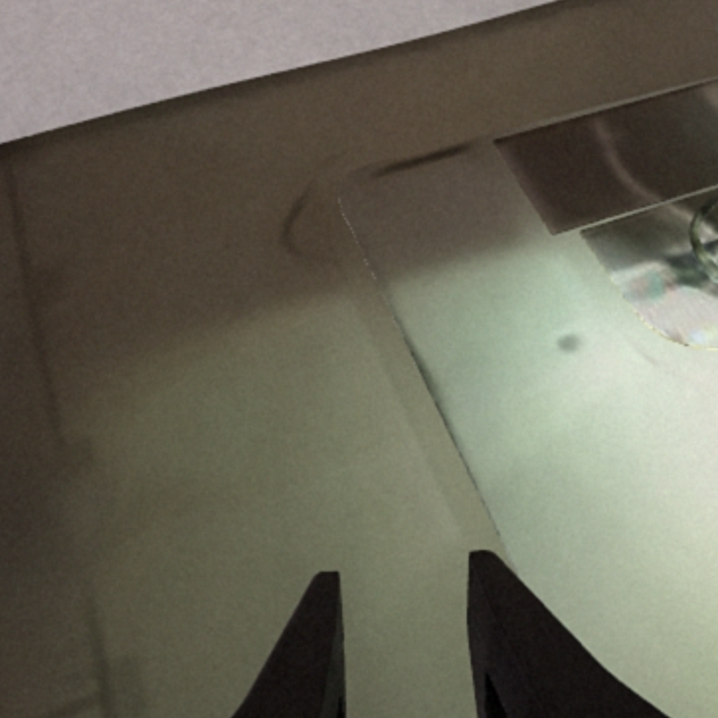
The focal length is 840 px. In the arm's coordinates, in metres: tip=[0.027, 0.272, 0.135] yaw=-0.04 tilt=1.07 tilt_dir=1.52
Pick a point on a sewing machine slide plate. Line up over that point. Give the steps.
Sewing machine slide plate: pixel (673, 161)
Spot straight below the gripper: (396, 683)
Offset right in the image ≈ 0.084 m
Offset up in the image ≈ 0.131 m
Image right, in the arm's axes = (cos(yaw), sin(yaw)) = (cos(-0.04), sin(-0.04)) = (0.999, -0.040)
Image up, in the arm's axes = (-sin(yaw), cos(yaw)) = (0.040, 0.999)
Move = offset right × image right + offset up × image up = 0.084 × (0.999, -0.040) + 0.131 × (0.040, 0.999) = (0.089, 0.128) m
New position = tip + move = (0.027, 0.272) + (0.089, 0.128) = (0.116, 0.400) m
Length of the move = √(0.089² + 0.128²) = 0.156 m
Lined up already (within 0.02 m)? 0.156 ≥ 0.02, so no
